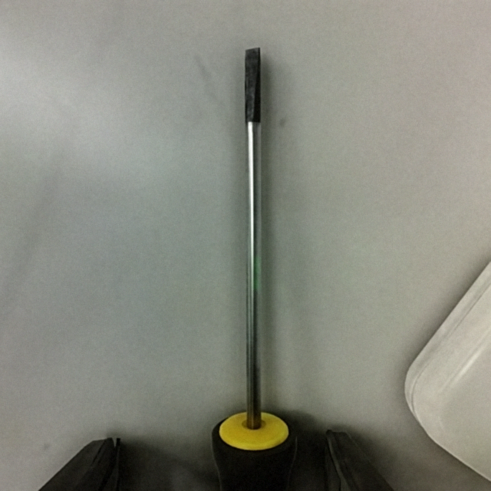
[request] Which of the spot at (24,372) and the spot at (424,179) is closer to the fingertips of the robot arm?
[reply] the spot at (24,372)
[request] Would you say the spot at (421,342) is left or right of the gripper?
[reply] right
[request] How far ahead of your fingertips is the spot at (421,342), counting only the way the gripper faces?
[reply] about 8mm
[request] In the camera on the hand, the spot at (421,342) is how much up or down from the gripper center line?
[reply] 27mm up
